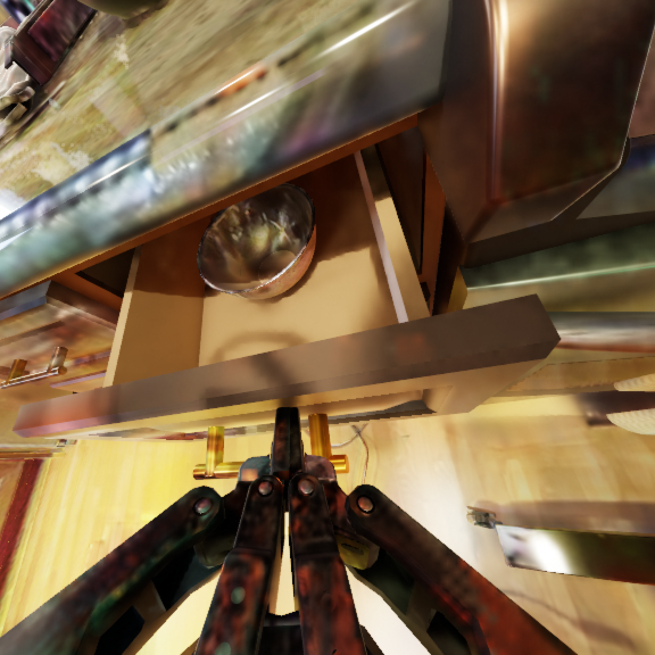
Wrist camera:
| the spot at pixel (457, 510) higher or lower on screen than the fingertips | Lower |
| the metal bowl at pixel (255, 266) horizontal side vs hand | Left |
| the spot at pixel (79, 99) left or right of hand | Left |
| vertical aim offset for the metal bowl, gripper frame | 4 centimeters up |
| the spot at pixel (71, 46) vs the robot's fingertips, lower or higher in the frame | Higher |
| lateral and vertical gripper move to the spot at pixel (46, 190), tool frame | 12 centimeters to the left; 11 centimeters up |
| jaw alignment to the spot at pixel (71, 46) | 21 centimeters to the left; 25 centimeters up |
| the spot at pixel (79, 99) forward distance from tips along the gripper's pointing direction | 11 centimeters |
